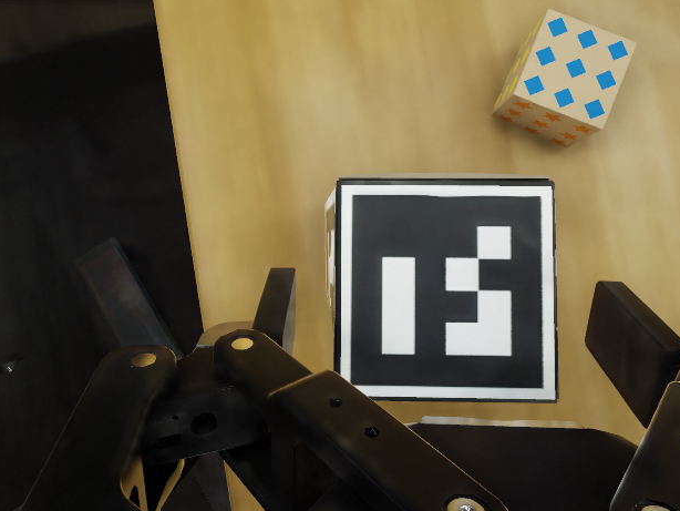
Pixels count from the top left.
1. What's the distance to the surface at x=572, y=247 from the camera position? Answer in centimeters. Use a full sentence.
The camera depth at the surface at x=572, y=247 is 19.7 cm.
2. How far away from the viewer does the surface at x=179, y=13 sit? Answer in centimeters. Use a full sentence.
The surface at x=179, y=13 has a depth from the camera of 20.2 cm.
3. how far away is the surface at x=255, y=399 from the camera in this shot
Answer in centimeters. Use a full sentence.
The surface at x=255, y=399 appears at a camera distance of 10.1 cm.
